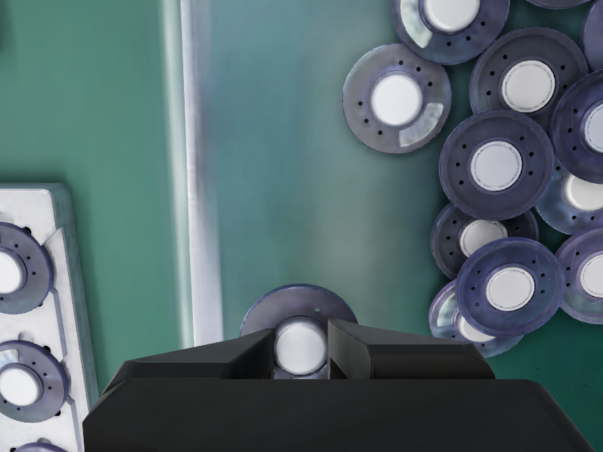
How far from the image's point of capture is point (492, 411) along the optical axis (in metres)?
0.077

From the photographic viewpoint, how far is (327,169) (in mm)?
200

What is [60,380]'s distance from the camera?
0.221 metres

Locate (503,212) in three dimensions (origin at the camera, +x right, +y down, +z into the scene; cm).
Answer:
(6.9, -0.5, 18.6)

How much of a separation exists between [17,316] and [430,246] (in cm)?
16.5

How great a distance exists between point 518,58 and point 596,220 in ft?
0.209

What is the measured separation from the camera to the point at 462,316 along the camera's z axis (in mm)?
191

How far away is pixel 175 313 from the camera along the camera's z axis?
0.735 feet

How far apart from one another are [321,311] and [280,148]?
0.222 feet

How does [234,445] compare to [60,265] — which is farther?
[60,265]

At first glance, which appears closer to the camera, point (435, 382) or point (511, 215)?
point (435, 382)

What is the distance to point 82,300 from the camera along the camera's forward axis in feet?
0.736

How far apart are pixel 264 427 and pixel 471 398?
0.101 ft

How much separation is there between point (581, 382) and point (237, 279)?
141mm

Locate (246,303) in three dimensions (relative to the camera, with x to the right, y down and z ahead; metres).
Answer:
(-0.022, 0.031, 0.218)

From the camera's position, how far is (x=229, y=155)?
20.3cm

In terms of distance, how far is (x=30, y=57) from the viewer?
0.202m

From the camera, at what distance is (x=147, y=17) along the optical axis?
194mm

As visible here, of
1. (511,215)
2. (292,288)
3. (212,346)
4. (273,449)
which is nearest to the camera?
(273,449)

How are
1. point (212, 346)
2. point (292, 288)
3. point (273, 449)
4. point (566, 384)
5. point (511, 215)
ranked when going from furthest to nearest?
point (566, 384) → point (511, 215) → point (292, 288) → point (212, 346) → point (273, 449)

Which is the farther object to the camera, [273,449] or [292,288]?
[292,288]

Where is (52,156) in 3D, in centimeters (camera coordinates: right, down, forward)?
(-9.7, -2.7, 21.2)
